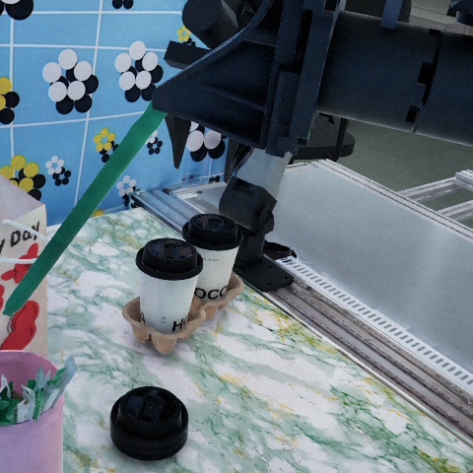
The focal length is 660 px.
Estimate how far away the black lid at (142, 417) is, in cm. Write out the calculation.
Real size ≈ 9.0 cm
Edges: (109, 417), (188, 417)
Size in pixels = 188 - 109 = 79 px
Distance = focal length × real size / size in pixels = 660 × 9.0 / 79 = 75.2 cm
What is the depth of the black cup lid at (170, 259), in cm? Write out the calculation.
Real size ≈ 9.0 cm
Edges: (135, 259), (202, 259)
Size in pixels = 202 - 135 = 67 px
Distance = focal length × real size / size in pixels = 660 × 9.0 / 67 = 88.7 cm
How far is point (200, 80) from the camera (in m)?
0.389
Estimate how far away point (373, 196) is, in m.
1.523
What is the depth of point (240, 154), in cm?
92.7
